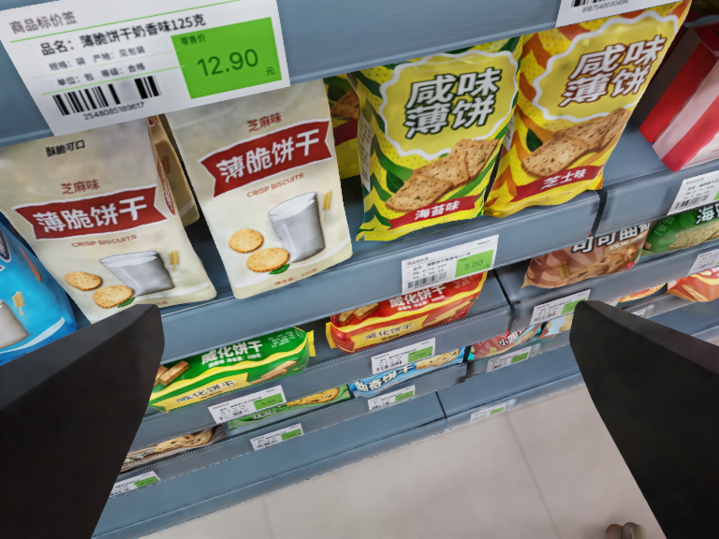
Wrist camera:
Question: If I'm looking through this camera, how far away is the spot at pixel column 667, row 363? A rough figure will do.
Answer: approx. 3 inches

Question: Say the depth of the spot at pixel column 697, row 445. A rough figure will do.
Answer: approx. 3 inches

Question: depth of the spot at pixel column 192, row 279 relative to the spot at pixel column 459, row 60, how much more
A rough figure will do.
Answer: approx. 3 inches

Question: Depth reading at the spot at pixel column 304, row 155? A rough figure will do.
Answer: approx. 12 inches

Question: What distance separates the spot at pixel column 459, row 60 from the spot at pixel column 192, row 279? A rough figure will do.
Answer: approx. 8 inches

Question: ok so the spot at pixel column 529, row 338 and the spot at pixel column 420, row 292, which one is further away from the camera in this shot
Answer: the spot at pixel column 529, row 338

